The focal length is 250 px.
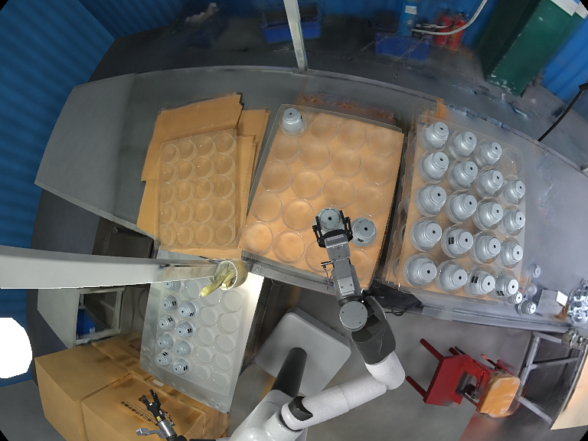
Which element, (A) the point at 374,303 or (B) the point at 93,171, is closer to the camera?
(A) the point at 374,303

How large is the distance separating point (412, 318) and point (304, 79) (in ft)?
5.779

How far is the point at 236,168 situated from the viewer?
1.123 m

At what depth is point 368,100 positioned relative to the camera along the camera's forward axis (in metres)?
1.108

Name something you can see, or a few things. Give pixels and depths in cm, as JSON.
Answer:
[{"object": "red stool", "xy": [447, 370], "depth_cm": 115.8}, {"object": "clear tray", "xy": [207, 182], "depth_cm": 112.5}, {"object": "grey upright post", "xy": [40, 274], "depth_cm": 18.7}]

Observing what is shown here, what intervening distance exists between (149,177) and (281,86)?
0.865 m

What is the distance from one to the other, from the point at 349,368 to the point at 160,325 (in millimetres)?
1380

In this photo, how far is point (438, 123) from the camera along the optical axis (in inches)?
24.77

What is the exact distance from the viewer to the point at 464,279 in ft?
1.814

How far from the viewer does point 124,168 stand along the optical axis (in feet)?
4.160

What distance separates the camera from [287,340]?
4.876 feet

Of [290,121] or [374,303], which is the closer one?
[374,303]

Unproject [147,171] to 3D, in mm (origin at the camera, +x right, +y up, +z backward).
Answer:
(-814, 274, -1199)

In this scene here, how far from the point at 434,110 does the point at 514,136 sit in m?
0.550

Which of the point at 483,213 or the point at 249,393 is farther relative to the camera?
the point at 249,393

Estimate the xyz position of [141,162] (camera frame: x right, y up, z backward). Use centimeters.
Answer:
(-90.0, 34.1, -124.9)

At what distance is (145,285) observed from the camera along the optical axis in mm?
1847

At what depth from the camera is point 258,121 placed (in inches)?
45.61
